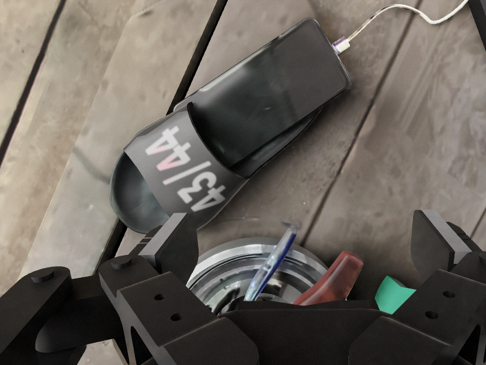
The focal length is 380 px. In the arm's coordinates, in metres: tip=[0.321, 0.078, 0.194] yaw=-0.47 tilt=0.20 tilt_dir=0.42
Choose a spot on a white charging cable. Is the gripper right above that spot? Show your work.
White charging cable: pixel (345, 44)
Going straight down, the gripper lands at: (275, 168)
Error right in the picture ≈ 0.064 m
Error up in the picture ≈ 0.111 m
Picture right, in the arm's axes = (cos(yaw), sin(yaw)) = (cos(-0.47), sin(-0.47)) = (0.892, -0.453)
Picture up, in the arm's axes = (-sin(yaw), cos(yaw)) = (0.453, 0.892)
Move = error right * picture right + error up * picture up = 0.064 * (0.892, -0.453) + 0.111 * (0.453, 0.892) = (0.107, 0.070) m
New position = tip + move = (0.321, 0.078) + (0.107, 0.070) = (0.428, 0.148) m
Length of the move = sqrt(0.107^2 + 0.070^2) = 0.128 m
Lined up (within 0.02 m)? 0.128 >= 0.02, so no
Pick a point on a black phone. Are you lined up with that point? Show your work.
Black phone: pixel (291, 79)
Going straight down, the gripper lands at: (275, 168)
Error right in the picture ≈ 0.015 m
Error up in the picture ≈ 0.081 m
Picture right, in the arm's axes = (cos(yaw), sin(yaw)) = (cos(-0.47), sin(-0.47)) = (0.892, -0.453)
Picture up, in the arm's axes = (-sin(yaw), cos(yaw)) = (0.453, 0.892)
Move = error right * picture right + error up * picture up = 0.015 * (0.892, -0.453) + 0.081 * (0.453, 0.892) = (0.050, 0.065) m
New position = tip + move = (0.321, 0.078) + (0.050, 0.065) = (0.371, 0.143) m
Length of the move = sqrt(0.050^2 + 0.065^2) = 0.082 m
Lined up (within 0.02 m)? 0.082 >= 0.02, so no
